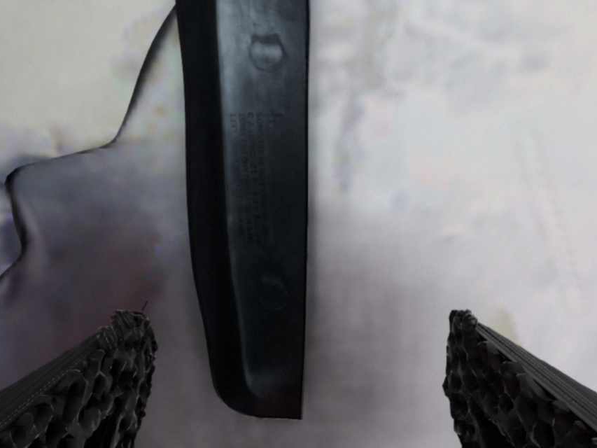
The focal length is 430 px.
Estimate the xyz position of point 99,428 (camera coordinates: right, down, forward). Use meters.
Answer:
(-0.038, 0.039, 0.082)

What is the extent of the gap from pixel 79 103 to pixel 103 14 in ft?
0.086

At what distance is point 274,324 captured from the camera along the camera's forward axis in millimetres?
154

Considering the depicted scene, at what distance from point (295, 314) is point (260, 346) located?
19 mm

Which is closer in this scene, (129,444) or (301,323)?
(129,444)

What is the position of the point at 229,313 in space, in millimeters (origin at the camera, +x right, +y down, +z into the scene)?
(-24, 32, 152)

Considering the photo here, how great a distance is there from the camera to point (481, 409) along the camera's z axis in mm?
83

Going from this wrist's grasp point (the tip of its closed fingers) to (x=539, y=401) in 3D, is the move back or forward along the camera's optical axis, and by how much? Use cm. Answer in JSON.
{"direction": "back", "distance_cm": 3.6}

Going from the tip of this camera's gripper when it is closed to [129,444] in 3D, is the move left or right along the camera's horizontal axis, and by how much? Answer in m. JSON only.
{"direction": "left", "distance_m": 0.034}

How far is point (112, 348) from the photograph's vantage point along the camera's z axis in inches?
3.11

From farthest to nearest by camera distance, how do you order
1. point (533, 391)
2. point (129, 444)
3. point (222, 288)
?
point (222, 288)
point (129, 444)
point (533, 391)

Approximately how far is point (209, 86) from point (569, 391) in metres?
0.114

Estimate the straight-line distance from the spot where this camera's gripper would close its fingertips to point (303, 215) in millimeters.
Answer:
53

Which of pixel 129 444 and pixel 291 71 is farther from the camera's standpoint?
pixel 291 71

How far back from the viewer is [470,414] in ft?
0.278

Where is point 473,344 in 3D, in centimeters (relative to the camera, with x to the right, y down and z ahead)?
(3.4, 2.3, 8.5)

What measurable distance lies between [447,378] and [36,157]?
5.34 inches

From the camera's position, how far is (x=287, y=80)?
0.131 metres

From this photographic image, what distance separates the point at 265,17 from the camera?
0.410ft

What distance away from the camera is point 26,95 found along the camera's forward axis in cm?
12.4

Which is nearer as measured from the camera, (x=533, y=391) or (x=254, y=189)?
(x=533, y=391)

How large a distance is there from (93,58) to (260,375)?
0.117 m

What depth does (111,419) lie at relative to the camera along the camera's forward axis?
0.266 ft

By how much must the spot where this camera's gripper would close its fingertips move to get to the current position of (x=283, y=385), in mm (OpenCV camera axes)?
(-5, 32, 55)

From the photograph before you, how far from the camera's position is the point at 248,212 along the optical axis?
0.146 metres

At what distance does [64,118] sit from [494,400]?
0.133 metres

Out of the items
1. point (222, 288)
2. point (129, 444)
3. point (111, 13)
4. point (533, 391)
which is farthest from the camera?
point (222, 288)
